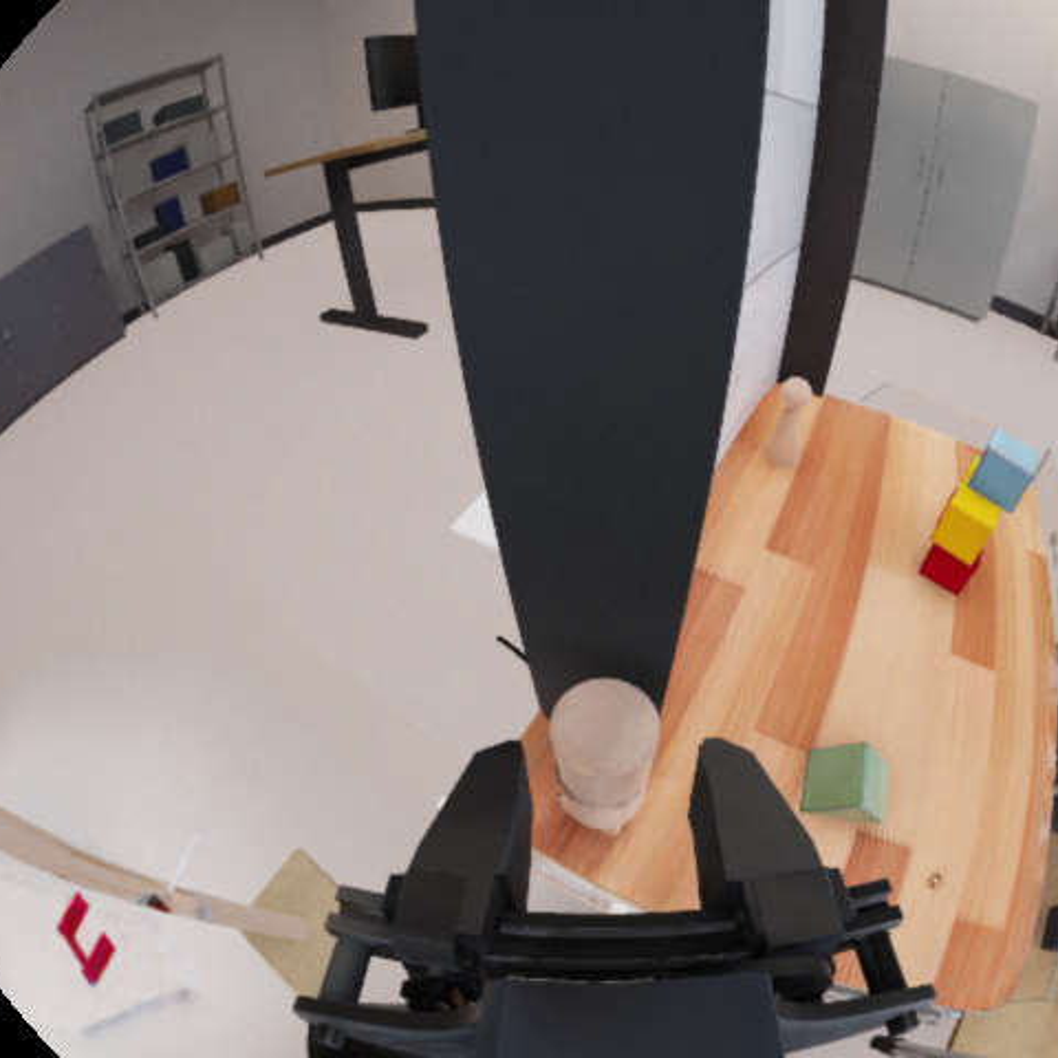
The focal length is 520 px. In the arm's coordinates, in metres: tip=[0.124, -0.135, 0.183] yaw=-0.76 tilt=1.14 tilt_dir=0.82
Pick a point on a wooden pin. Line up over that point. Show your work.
Wooden pin: pixel (785, 433)
Spot straight below the gripper: (610, 843)
Error right in the picture ≈ 0.116 m
Error up in the picture ≈ 0.230 m
Picture right, in the arm's axes = (cos(yaw), sin(yaw)) = (cos(-0.76), sin(-0.76)) = (0.725, -0.689)
Picture up, in the arm's axes = (-sin(yaw), cos(yaw)) = (0.689, 0.725)
Move = error right * picture right + error up * picture up = 0.116 * (0.725, -0.689) + 0.230 * (0.689, 0.725) = (0.243, 0.087) m
Target = tip + move = (0.124, -0.135) + (0.243, 0.087) = (0.367, -0.048) m
Length of the move = sqrt(0.243^2 + 0.087^2) = 0.258 m
Lined up before the move (within 0.02 m)? 0.258 >= 0.02, so no
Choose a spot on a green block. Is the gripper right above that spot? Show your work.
Green block: pixel (845, 779)
Spot straight below the gripper: (610, 843)
Error right in the picture ≈ 0.094 m
Error up in the picture ≈ 0.015 m
Picture right, in the arm's axes = (cos(yaw), sin(yaw)) = (cos(-0.76), sin(-0.76)) = (0.725, -0.689)
Picture up, in the arm's axes = (-sin(yaw), cos(yaw)) = (0.689, 0.725)
Move = error right * picture right + error up * picture up = 0.094 * (0.725, -0.689) + 0.015 * (0.689, 0.725) = (0.078, -0.054) m
Target = tip + move = (0.124, -0.135) + (0.078, -0.054) = (0.202, -0.189) m
Length of the move = sqrt(0.078^2 + (-0.054)^2) = 0.095 m
Lined up (within 0.02 m)? 0.095 >= 0.02, so no
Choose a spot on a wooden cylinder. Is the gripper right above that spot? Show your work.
Wooden cylinder: pixel (613, 737)
Spot straight below the gripper: (610, 843)
Error right in the picture ≈ 0.000 m
Error up in the picture ≈ 0.014 m
Picture right, in the arm's axes = (cos(yaw), sin(yaw)) = (cos(-0.76), sin(-0.76)) = (0.725, -0.689)
Picture up, in the arm's axes = (-sin(yaw), cos(yaw)) = (0.689, 0.725)
Move = error right * picture right + error up * picture up = 0.000 * (0.725, -0.689) + 0.014 * (0.689, 0.725) = (0.010, 0.010) m
Target = tip + move = (0.124, -0.135) + (0.010, 0.010) = (0.134, -0.125) m
Length of the move = sqrt(0.010^2 + 0.010^2) = 0.014 m
Lined up (within 0.02 m)? 0.014 < 0.02, so yes
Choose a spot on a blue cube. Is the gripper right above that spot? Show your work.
Blue cube: pixel (1006, 452)
Spot straight below the gripper: (610, 843)
Error right in the picture ≈ 0.204 m
Error up in the picture ≈ 0.138 m
Picture right, in the arm's axes = (cos(yaw), sin(yaw)) = (cos(-0.76), sin(-0.76)) = (0.725, -0.689)
Picture up, in the arm's axes = (-sin(yaw), cos(yaw)) = (0.689, 0.725)
Move = error right * picture right + error up * picture up = 0.204 * (0.725, -0.689) + 0.138 * (0.689, 0.725) = (0.243, -0.041) m
Target = tip + move = (0.124, -0.135) + (0.243, -0.041) = (0.367, -0.176) m
Length of the move = sqrt(0.243^2 + (-0.041)^2) = 0.246 m
Lined up (within 0.02 m)? 0.246 >= 0.02, so no
